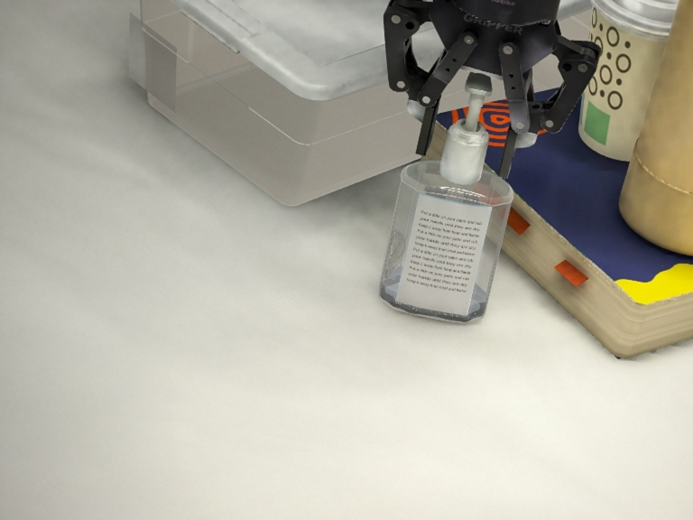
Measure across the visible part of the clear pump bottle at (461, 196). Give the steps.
Actual span ≈ 7.4 cm
Edge pixels: (399, 184), (510, 206)
Span in the image = √((510 − 399)² + (206 − 184)²) = 113 px
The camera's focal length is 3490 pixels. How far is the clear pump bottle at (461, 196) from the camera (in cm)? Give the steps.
Distance = focal length × actual span / span in the image = 3490 × 7.4 / 113 = 228.5 cm
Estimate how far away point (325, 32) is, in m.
2.370
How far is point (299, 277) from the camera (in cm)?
233.3
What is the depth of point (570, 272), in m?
2.343
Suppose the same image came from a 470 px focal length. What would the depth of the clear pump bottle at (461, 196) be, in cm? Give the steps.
Distance = focal length × actual span / span in the image = 470 × 7.4 / 113 = 30.8 cm
